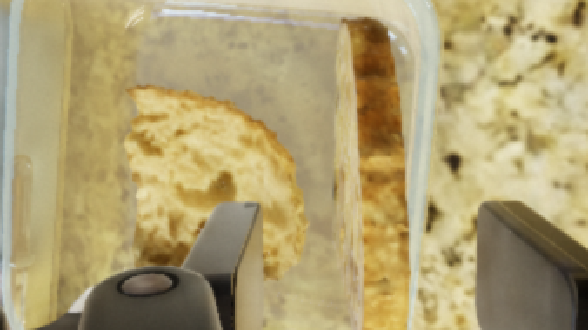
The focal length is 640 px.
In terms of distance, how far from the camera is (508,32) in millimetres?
232

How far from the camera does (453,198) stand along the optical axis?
0.815 ft

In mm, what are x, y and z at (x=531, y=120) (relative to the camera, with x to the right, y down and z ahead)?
(87, -17, 233)

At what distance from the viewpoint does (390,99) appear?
6.82 inches

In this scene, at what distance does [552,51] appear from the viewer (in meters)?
0.227

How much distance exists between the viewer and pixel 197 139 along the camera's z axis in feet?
0.876

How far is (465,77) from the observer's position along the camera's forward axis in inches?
9.44

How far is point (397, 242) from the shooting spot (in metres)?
0.166

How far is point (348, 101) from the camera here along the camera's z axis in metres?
0.198

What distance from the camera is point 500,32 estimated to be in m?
0.233
